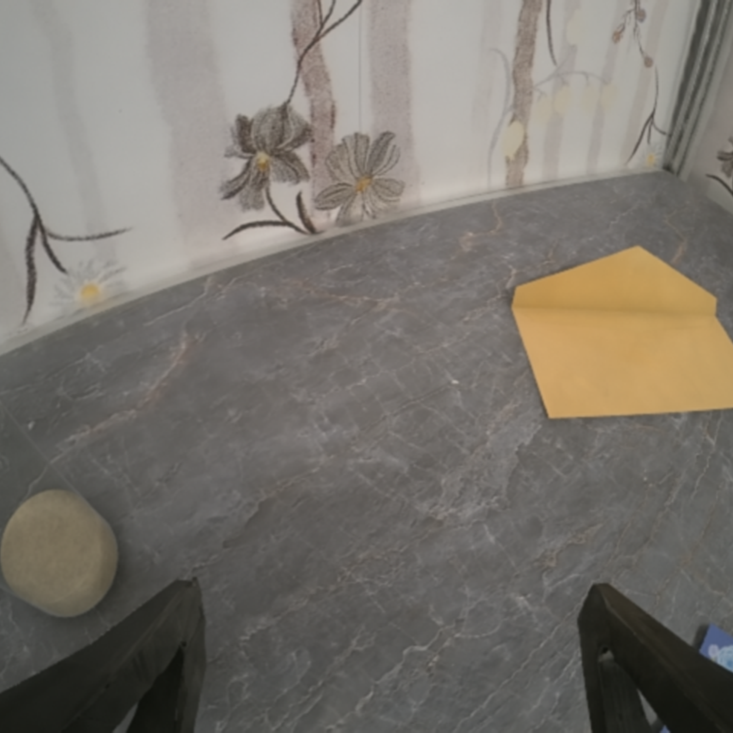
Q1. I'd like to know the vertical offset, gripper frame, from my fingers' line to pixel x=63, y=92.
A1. 17.8 centimeters up.

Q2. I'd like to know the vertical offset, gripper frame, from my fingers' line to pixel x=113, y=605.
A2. 10.8 centimeters down.

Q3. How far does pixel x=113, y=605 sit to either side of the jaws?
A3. 14.8 centimeters to the left.

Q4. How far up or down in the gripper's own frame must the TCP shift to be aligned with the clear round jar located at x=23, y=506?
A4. 1.8 centimeters down.

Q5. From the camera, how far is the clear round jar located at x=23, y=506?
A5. About 14.0 centimeters.

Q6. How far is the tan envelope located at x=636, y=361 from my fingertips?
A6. About 31.7 centimeters.

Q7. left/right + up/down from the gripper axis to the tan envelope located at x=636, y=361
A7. 19.2 centimeters to the right, then 4.0 centimeters down.

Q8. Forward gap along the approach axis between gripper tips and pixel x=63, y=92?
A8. About 25.4 centimeters.

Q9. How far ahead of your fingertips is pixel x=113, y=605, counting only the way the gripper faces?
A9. About 7.4 centimeters.

